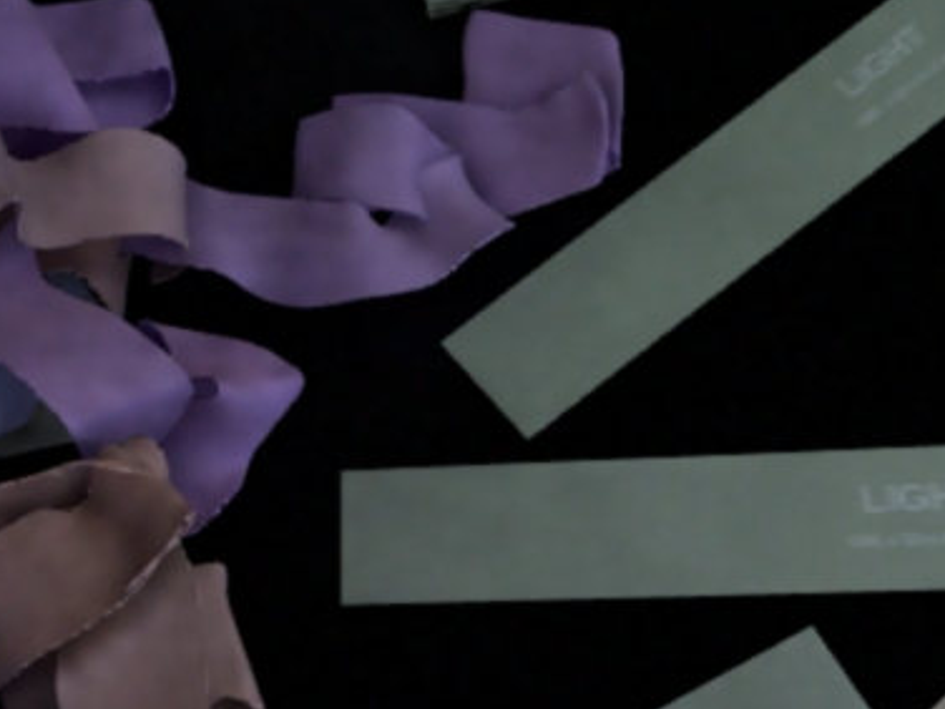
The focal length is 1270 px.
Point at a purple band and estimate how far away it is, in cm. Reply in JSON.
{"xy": [516, 157], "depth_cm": 48.4}
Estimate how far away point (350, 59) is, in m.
0.522
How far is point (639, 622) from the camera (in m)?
0.436
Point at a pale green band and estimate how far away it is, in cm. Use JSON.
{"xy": [539, 350], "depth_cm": 46.9}
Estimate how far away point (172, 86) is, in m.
0.508
